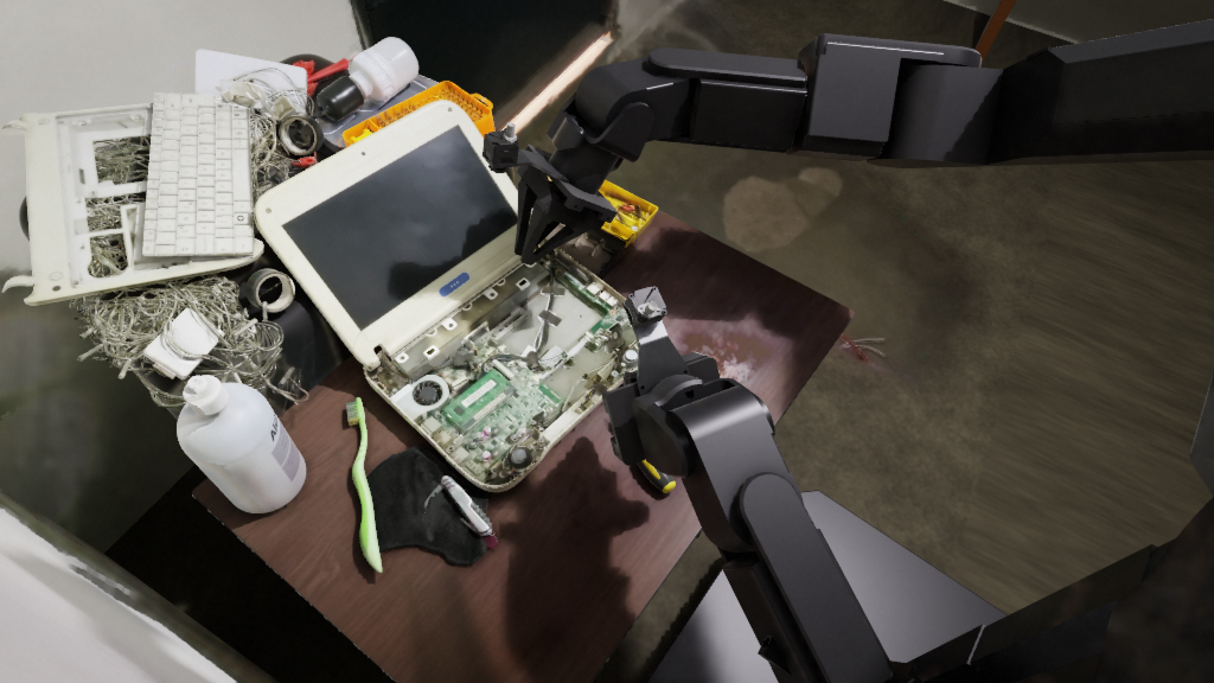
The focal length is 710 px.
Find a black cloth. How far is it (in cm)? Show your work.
Location: (406, 476)
Endpoints: (374, 517), (487, 497)
Size in the image = √((487 - 374)² + (517 - 497)²) = 115 px
Physical size ≈ 10.4 cm
Distance from the camera = focal length × physical size / size in the image = 710 × 10.4 / 115 = 64.2 cm
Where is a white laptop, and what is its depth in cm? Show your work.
Location: (403, 240)
Endpoints: (336, 153), (572, 429)
Size in the image = √((572 - 336)² + (429 - 153)²) = 363 px
Physical size ≈ 37.0 cm
Distance from the camera = focal length × physical size / size in the image = 710 × 37.0 / 363 = 72.4 cm
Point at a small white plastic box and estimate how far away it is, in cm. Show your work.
Location: (189, 325)
Endpoints: (176, 317), (210, 352)
Size in the image = √((210 - 176)² + (352 - 317)²) = 49 px
Physical size ≈ 4.1 cm
Distance from the camera = focal length × physical size / size in the image = 710 × 4.1 / 49 = 59.4 cm
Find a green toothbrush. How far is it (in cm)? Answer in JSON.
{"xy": [368, 550], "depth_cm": 63.7}
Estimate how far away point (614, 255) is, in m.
0.859
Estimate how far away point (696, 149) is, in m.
2.111
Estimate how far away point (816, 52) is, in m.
0.660
